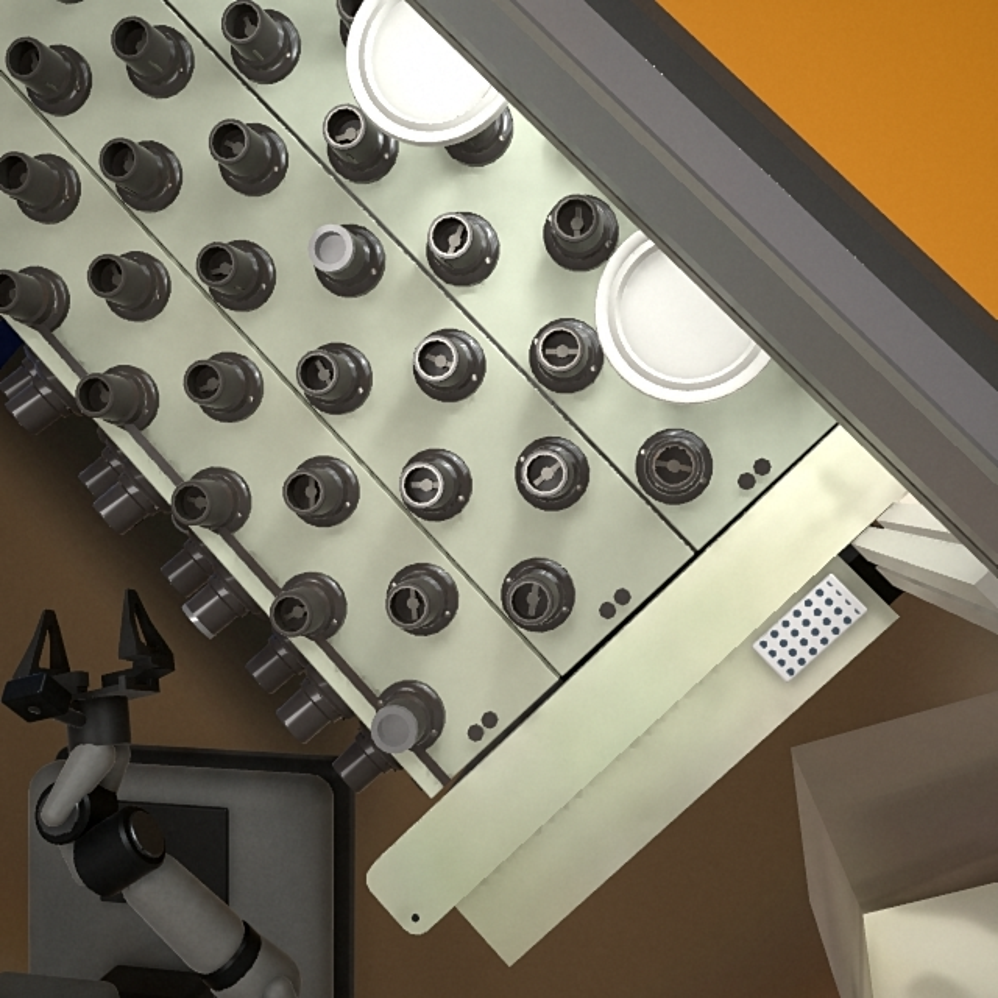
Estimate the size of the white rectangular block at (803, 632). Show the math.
True span ≈ 8.2 cm
Edge pixels: (769, 665), (849, 591)
Span in the image = sqrt((849 - 769)^2 + (665 - 591)^2) = 109 px
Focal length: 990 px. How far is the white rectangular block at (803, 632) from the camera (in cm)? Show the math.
Distance = focal length * true span / span in the image = 990 * 8.2 / 109 = 74.5 cm
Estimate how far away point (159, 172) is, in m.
0.830
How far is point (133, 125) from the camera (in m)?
0.855
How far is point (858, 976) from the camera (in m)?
0.989
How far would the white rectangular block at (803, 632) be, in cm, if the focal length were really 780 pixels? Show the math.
Distance = focal length * true span / span in the image = 780 * 8.2 / 109 = 58.7 cm
